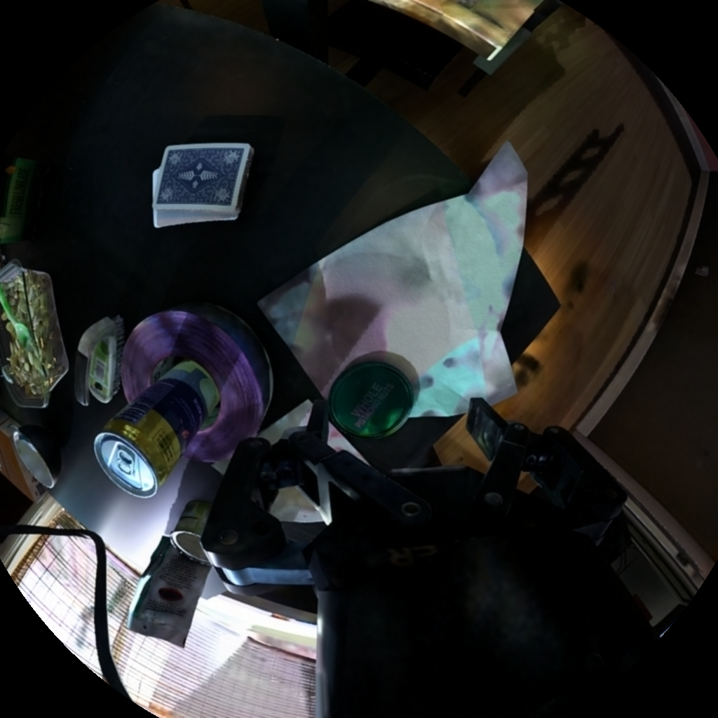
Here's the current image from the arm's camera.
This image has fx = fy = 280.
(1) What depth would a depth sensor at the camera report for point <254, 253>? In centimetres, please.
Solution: Around 23.1 centimetres
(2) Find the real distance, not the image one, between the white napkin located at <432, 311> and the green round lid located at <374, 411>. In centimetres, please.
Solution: Around 11.6 centimetres
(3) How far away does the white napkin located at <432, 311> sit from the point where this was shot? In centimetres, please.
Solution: Around 26.2 centimetres
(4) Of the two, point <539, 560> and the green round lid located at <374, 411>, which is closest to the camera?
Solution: Point <539, 560>
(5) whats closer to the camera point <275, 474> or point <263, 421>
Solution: Point <275, 474>
